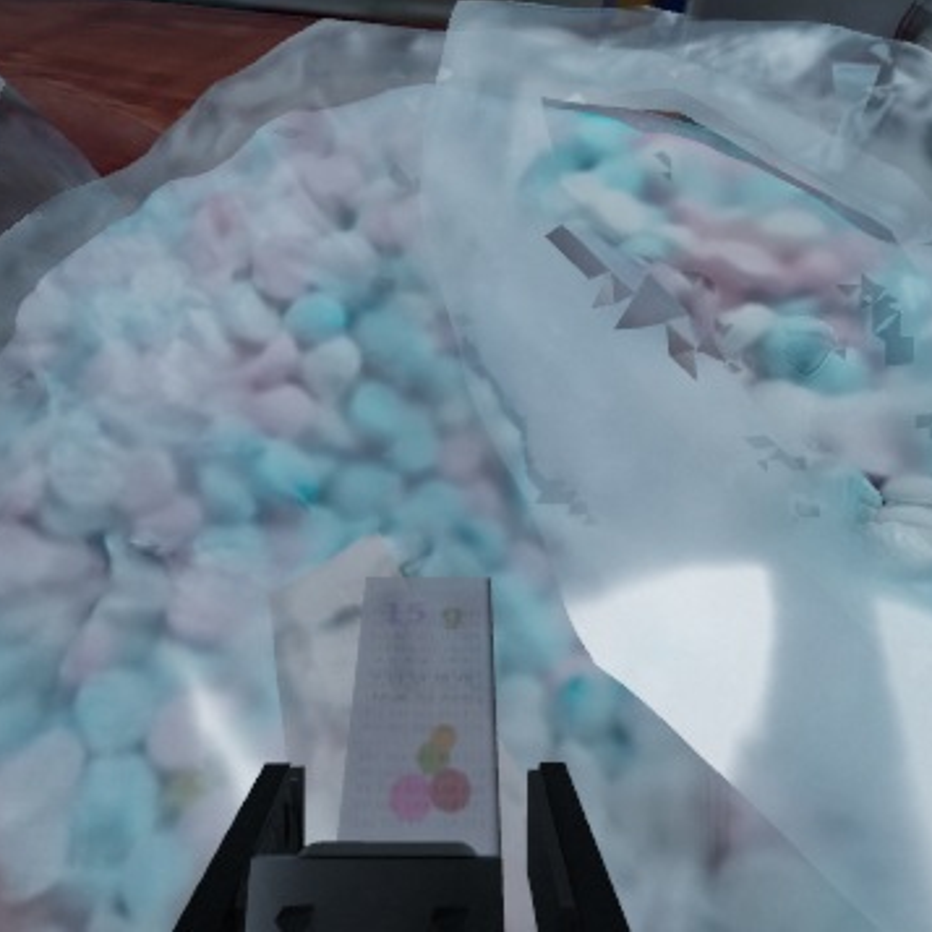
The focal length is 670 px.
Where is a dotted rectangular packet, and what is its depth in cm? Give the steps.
Position in the image: (447, 687)
Edges: (349, 716), (495, 716)
Size in the image = 495 − 349 = 146 px
True size ≈ 4.5 cm
Depth = focal length × true size / size in the image = 670 × 4.5 / 146 = 20.7 cm
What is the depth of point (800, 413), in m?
0.24
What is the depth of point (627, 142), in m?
0.33
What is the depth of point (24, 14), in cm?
108.0
